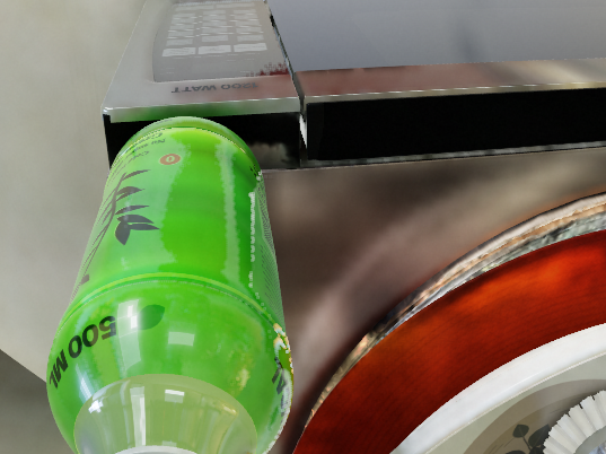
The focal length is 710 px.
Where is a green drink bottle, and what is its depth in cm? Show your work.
Position in the image: (151, 293)
Endpoints: (46, 378), (287, 340)
Size in the image = sqrt((287 - 46)^2 + (378 - 340)^2) = 244 px
Actual size: about 6.3 cm
Depth = focal length * actual size / size in the image = 710 * 6.3 / 244 = 18.3 cm
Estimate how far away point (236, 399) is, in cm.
15.6
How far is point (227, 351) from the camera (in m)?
0.160
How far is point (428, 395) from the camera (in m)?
0.355
